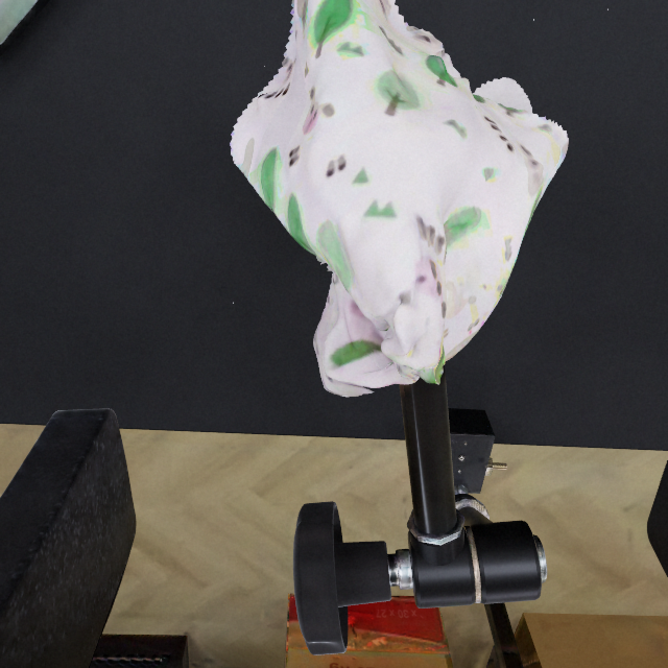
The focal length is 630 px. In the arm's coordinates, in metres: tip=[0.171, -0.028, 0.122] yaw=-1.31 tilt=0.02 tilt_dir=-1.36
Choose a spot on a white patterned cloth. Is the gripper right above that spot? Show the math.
White patterned cloth: pixel (418, 236)
Where the gripper would land: (360, 254)
Error right in the picture ≈ 0.013 m
Error up in the picture ≈ 0.004 m
Picture right, in the arm's axes = (cos(yaw), sin(yaw)) = (cos(-1.31), sin(-1.31)) = (0.258, -0.966)
Picture up, in the arm's axes = (-sin(yaw), cos(yaw)) = (0.966, 0.258)
Move = error right × picture right + error up × picture up = 0.013 × (0.258, -0.966) + 0.004 × (0.966, 0.258) = (0.007, -0.012) m
Goal = tip + move = (0.171, -0.028) + (0.007, -0.012) = (0.178, -0.040) m
Length of the move = √(0.007² + (-0.012)²) = 0.014 m
Lined up (within 0.02 m)? 0.014 < 0.02, so yes
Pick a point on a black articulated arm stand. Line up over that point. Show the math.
Black articulated arm stand: pixel (448, 574)
Where the gripper would land: (360, 254)
Error right in the picture ≈ 0.047 m
Error up in the picture ≈ -0.183 m
Picture right, in the arm's axes = (cos(yaw), sin(yaw)) = (cos(-1.31), sin(-1.31)) = (0.258, -0.966)
Picture up, in the arm's axes = (-sin(yaw), cos(yaw)) = (0.966, 0.258)
Move = error right × picture right + error up × picture up = 0.047 × (0.258, -0.966) + (-0.183) × (0.966, 0.258) = (-0.165, -0.093) m
Goal = tip + move = (0.171, -0.028) + (-0.165, -0.093) = (0.006, -0.121) m
Length of the move = √((-0.165)² + (-0.093)²) = 0.189 m
Lined up to begin with (within 0.02 m)? 0.189 ≥ 0.02, so no
